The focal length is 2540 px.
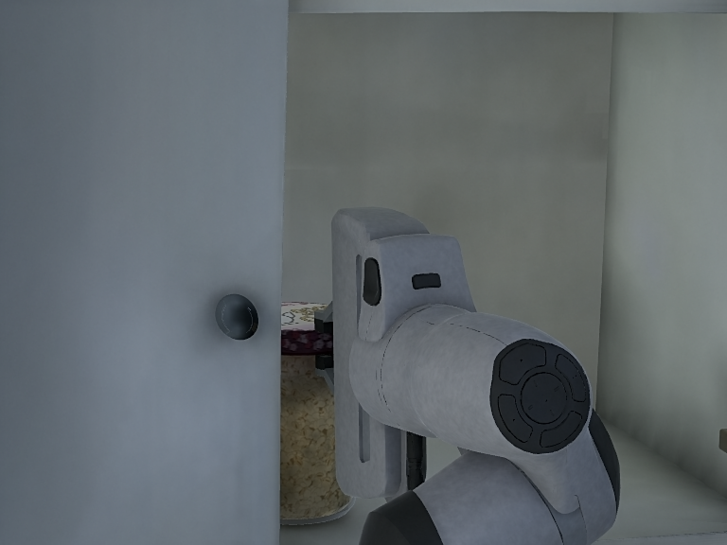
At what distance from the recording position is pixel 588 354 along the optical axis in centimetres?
217.8

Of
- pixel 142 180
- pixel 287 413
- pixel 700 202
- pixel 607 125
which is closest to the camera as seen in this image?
pixel 142 180

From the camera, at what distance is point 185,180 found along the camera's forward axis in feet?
5.481

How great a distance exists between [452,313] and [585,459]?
0.134m

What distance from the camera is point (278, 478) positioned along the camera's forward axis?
1.728 m

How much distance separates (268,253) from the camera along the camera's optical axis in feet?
5.567

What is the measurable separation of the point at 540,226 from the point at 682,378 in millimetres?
210

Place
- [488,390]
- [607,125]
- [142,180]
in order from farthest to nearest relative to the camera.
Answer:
1. [607,125]
2. [142,180]
3. [488,390]

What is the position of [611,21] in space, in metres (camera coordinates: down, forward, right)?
(-0.210, 2.124, 0.207)

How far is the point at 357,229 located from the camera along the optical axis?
67.32 inches

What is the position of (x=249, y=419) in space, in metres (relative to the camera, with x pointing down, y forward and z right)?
(0.100, 1.715, -0.077)

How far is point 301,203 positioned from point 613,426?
32.7 centimetres

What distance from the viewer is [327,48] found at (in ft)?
6.777

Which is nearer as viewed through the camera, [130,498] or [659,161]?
[130,498]

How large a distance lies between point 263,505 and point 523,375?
256mm

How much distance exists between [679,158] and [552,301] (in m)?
0.215

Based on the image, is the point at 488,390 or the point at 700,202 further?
the point at 700,202

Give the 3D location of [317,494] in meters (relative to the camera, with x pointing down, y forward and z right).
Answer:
(0.161, 1.839, -0.033)

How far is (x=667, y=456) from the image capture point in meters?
2.040

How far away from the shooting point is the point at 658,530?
1852mm

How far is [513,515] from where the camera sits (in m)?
1.596

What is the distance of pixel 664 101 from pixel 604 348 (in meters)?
0.249

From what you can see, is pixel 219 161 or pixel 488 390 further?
pixel 219 161
